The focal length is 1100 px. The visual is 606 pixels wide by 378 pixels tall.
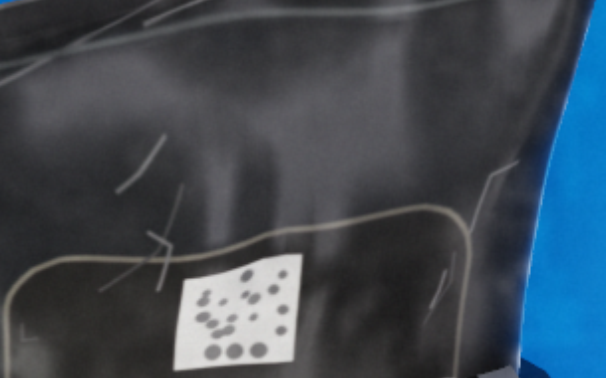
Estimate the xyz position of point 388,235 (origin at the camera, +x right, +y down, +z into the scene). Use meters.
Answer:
(0.010, 0.005, 0.124)

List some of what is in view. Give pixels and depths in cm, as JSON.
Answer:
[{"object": "black package", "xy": [277, 263], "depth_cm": 12.2}]

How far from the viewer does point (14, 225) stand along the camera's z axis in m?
0.118

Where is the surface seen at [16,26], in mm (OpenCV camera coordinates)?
(-29, -17, 111)

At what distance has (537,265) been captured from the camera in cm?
19.6

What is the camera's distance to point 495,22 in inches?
5.00

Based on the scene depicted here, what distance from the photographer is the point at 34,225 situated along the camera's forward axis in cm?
11.8

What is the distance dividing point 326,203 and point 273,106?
0.012 meters

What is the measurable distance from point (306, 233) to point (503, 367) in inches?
1.39

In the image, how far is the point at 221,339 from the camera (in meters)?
0.125

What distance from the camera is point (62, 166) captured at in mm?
117

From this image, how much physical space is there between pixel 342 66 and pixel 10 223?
4.0 cm

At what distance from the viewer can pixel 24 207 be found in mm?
117

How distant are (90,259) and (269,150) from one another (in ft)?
0.075

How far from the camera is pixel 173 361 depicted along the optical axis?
0.410 ft
